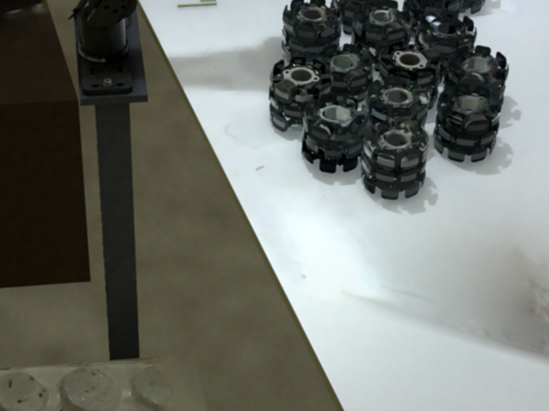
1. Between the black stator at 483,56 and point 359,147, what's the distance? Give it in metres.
roughly 0.25 m
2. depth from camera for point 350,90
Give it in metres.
roughly 2.11 m
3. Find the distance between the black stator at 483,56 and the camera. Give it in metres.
roughly 2.09 m
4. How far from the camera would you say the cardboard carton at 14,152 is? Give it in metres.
roughly 2.70 m
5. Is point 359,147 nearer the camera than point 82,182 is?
yes
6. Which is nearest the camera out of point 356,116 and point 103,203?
point 356,116
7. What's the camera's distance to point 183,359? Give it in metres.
roughly 2.34 m
